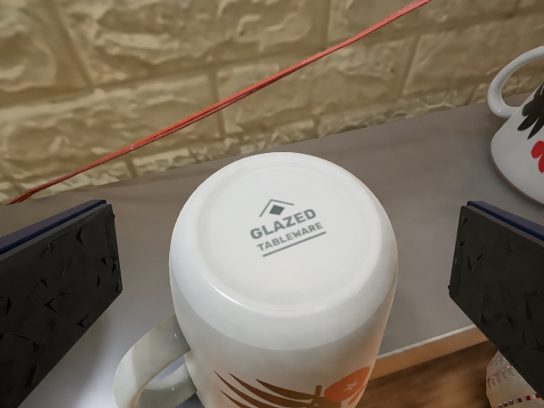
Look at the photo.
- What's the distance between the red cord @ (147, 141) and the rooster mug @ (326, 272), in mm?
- ~146 mm
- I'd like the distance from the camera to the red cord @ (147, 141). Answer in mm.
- ~187 mm
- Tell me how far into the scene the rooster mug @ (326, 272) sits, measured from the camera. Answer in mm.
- ~76 mm
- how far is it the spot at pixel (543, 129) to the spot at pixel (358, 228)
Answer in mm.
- ~169 mm
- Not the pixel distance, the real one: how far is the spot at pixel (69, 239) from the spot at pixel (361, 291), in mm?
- ~62 mm
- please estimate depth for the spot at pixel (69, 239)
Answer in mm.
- ~70 mm
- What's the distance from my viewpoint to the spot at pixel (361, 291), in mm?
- ~73 mm
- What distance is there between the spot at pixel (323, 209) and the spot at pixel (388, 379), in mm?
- ~193 mm
